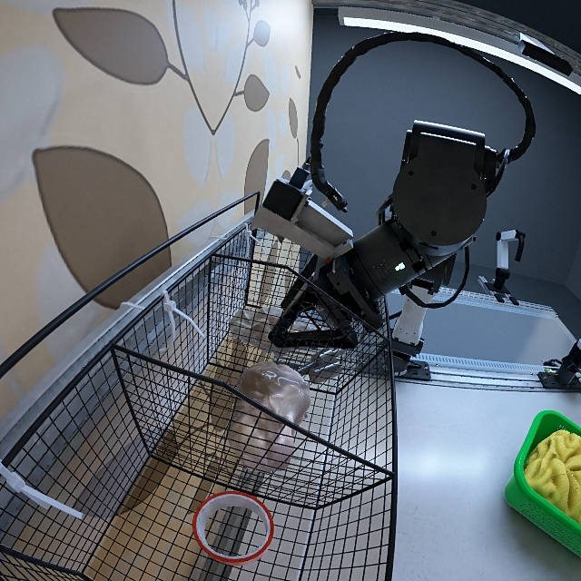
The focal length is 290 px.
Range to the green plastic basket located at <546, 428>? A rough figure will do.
Somewhere near 17 inches.
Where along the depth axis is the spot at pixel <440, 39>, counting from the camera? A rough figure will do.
Roughly 5 inches.
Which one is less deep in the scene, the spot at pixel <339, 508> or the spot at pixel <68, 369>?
The spot at pixel <68, 369> is closer.
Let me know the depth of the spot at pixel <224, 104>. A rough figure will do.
That's 10 inches.
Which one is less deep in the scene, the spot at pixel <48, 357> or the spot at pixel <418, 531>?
The closer one is the spot at pixel <48, 357>.
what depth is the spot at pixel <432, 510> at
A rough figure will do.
Somewhere near 15 inches.
